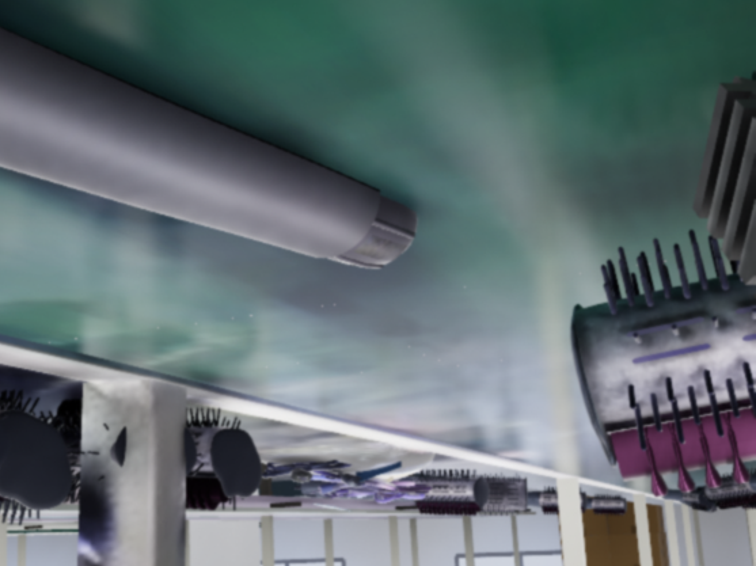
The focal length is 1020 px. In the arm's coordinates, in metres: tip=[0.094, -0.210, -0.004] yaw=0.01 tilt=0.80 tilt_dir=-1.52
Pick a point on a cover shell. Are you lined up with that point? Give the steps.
Cover shell: pixel (53, 95)
Going straight down, the gripper lands: above the image
Error right in the image: about -0.057 m
Error up in the image: about -0.135 m
Image right, in the arm's axes = (cos(yaw), sin(yaw)) = (cos(0.01), sin(0.01)) = (1.000, 0.010)
Image up, in the arm's axes = (-sin(yaw), cos(yaw)) = (-0.010, 1.000)
Move = error right * image right + error up * image up = -0.057 * (1.000, 0.010) + (-0.135) * (-0.010, 1.000) = (-0.056, -0.136) m
New position = tip + move = (0.094, -0.210) + (-0.056, -0.136) = (0.038, -0.346) m
Length of the move = sqrt((-0.056)^2 + (-0.136)^2) = 0.147 m
Lined up (within 0.02 m)? 0.147 >= 0.02, so no
